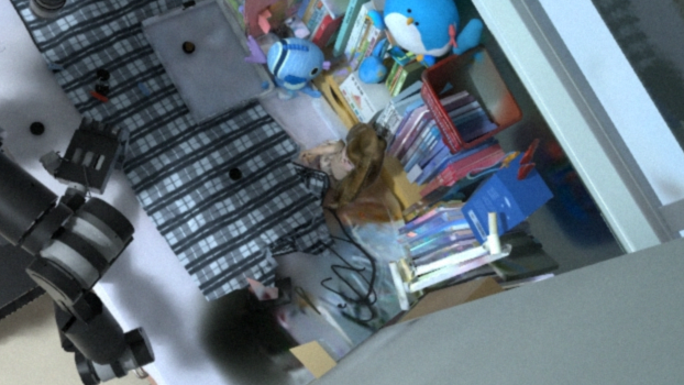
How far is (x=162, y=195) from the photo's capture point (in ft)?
6.035

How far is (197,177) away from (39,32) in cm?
52.0

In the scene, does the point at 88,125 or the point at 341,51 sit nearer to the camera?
the point at 88,125

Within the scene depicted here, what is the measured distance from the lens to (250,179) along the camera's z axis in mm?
1915

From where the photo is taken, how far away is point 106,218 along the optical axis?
1.242m

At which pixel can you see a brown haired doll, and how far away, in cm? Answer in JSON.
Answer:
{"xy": [363, 149], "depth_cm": 181.1}

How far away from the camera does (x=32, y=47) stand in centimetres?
185.9

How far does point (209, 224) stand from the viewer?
185.1 centimetres

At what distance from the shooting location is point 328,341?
1.878 m

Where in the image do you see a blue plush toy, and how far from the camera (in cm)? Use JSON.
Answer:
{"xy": [288, 72], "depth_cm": 188.6}

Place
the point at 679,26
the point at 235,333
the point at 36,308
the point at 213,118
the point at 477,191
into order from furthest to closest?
the point at 36,308 > the point at 213,118 > the point at 235,333 > the point at 477,191 > the point at 679,26

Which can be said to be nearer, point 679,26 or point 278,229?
point 679,26

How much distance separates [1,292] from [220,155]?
27.52 inches

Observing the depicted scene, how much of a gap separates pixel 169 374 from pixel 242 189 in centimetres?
47.3

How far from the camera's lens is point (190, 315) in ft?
5.899

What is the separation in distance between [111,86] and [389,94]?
687 millimetres

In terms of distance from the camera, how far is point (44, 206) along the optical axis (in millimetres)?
1203

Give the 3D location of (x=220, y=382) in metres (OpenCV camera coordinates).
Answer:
(-0.282, 0.441, 1.776)

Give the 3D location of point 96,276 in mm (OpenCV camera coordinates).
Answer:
(-398, 136, 1240)

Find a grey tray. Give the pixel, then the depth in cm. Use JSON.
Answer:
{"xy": [218, 32], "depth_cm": 201.1}
